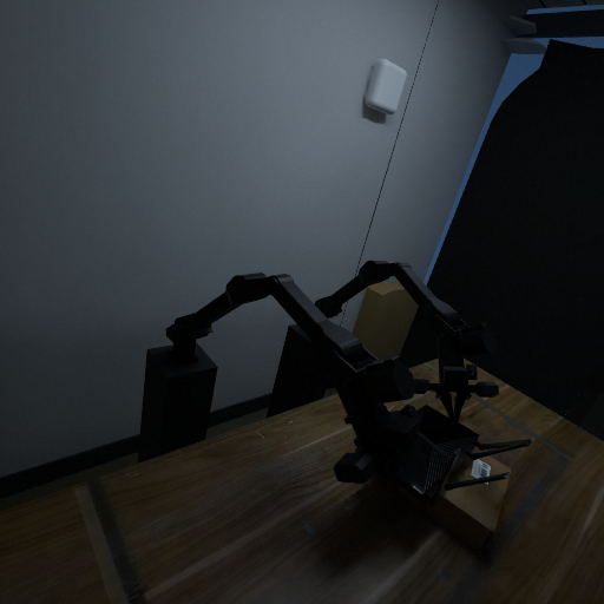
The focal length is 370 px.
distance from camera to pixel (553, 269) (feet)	7
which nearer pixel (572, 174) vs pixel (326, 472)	pixel (326, 472)
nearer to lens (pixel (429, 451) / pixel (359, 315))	pixel (429, 451)
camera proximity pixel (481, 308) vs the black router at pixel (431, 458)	black router at pixel (431, 458)
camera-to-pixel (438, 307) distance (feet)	3
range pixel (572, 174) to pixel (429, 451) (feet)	7
